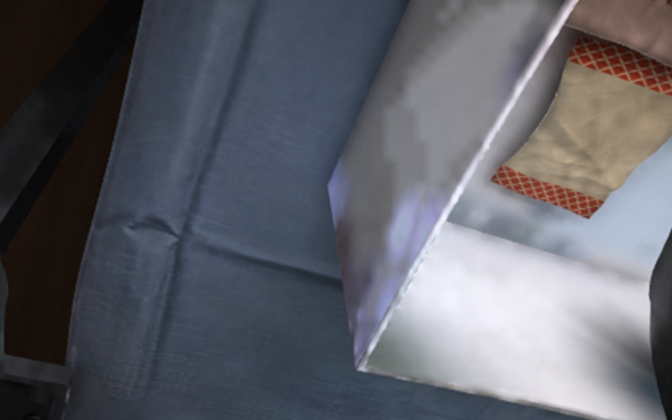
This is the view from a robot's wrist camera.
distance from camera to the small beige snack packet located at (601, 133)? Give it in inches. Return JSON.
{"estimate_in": 9.9}
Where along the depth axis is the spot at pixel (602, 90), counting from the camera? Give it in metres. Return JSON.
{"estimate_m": 0.245}
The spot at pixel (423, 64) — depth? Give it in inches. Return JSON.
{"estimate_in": 7.7}
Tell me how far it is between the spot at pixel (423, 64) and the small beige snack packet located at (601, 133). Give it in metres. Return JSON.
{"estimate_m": 0.098}
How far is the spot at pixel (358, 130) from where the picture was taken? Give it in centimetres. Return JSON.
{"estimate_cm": 25.6}
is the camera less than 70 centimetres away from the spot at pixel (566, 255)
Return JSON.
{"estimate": true}
